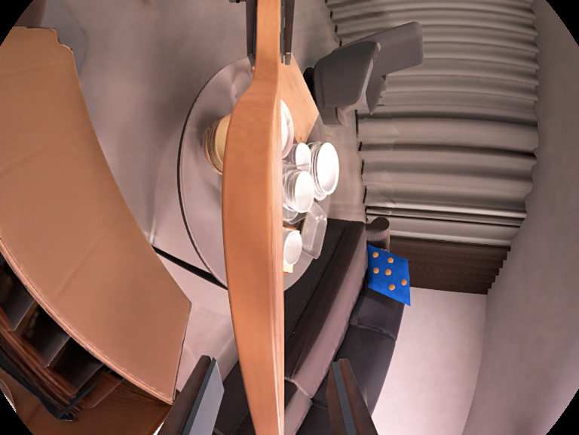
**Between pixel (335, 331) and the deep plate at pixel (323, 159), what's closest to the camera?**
deep plate at pixel (323, 159)

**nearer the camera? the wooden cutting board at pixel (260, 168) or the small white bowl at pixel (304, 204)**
wooden cutting board

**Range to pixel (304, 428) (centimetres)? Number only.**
109

